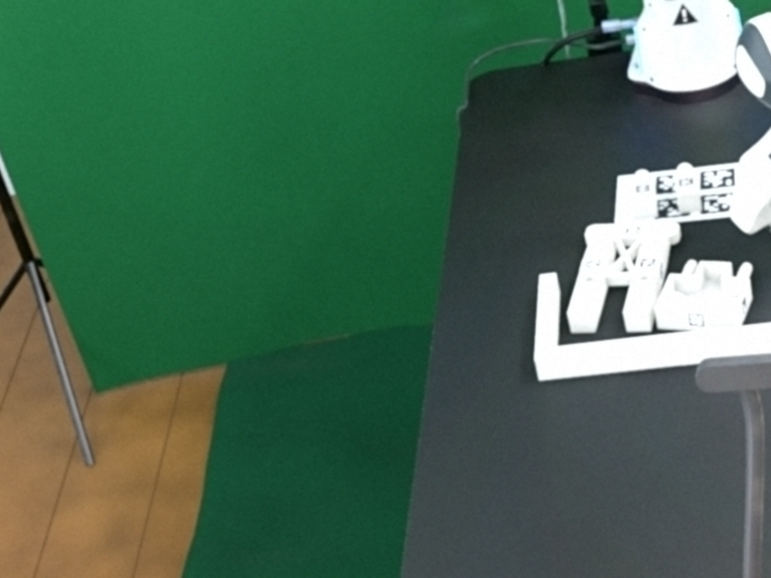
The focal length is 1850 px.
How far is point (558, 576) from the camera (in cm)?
195.5
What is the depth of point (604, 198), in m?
2.54
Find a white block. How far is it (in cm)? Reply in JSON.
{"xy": [639, 202], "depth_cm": 245.6}
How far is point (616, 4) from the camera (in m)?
3.21
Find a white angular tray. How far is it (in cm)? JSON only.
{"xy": [723, 309], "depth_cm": 224.9}
